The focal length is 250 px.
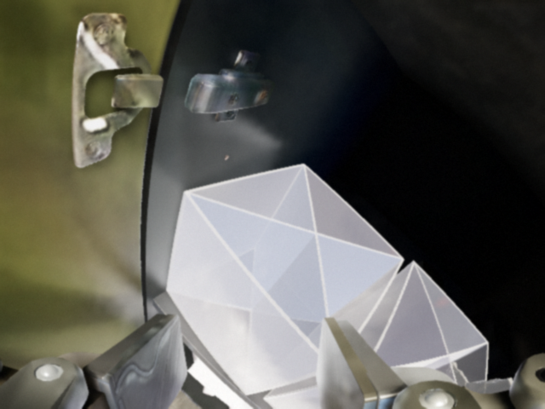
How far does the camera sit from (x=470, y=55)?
95 mm

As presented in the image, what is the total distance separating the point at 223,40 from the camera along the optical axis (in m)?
0.102

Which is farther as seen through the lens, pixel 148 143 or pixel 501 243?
pixel 501 243

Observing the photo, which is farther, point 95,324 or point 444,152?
point 444,152

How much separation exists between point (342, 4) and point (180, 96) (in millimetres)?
143

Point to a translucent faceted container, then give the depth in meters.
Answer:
(238,238), 0.196 meters

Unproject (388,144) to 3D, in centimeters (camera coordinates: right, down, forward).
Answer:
(28.6, -14.8, 55.3)

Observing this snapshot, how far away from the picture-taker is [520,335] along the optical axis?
0.920ft

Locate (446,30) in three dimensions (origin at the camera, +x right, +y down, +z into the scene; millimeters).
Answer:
(94, -94, 87)

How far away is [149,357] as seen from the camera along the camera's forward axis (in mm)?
42

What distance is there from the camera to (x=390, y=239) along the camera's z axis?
54.5 centimetres

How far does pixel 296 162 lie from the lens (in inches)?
12.34

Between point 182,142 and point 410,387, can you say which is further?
point 182,142

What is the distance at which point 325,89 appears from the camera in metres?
0.228

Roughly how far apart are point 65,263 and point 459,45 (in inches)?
9.91

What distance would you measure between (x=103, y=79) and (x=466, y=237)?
0.713m

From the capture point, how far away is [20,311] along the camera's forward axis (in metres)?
0.073

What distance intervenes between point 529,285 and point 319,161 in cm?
60.9
